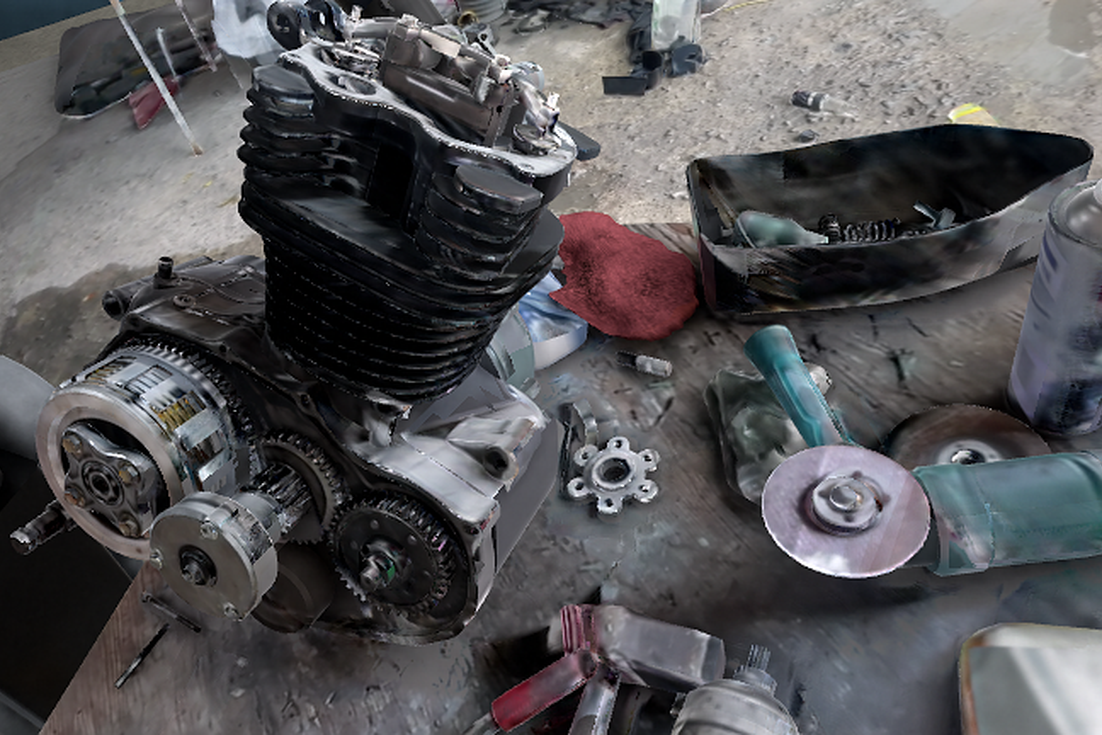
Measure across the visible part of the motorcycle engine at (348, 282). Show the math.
Actual size ≈ 32.7 cm
Edge pixels: (240, 620), (432, 25)
Size in pixels = √((432 - 240)² + (620 - 25)²) = 625 px
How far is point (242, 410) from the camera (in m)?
0.511
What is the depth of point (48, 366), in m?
2.223
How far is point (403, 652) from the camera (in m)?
0.599
